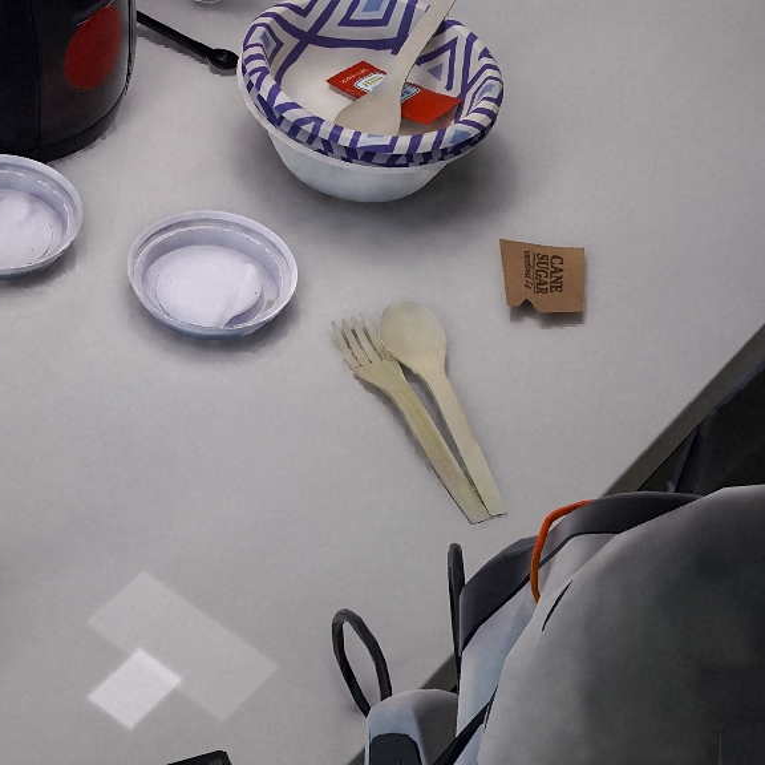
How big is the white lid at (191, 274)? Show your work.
True size ≈ 9.3 cm
Endpoints: (127, 274), (297, 274)
Size in the image = 297 - 127 = 170 px
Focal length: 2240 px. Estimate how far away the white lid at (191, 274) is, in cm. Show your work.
Depth = focal length * true size / size in the image = 2240 * 9.3 / 170 = 122.5 cm
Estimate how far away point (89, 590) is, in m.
1.09
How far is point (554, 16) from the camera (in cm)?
144.3
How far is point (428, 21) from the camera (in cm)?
131.2
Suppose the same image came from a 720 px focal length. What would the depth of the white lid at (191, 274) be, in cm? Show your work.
Depth = focal length * true size / size in the image = 720 * 9.3 / 170 = 39.4 cm
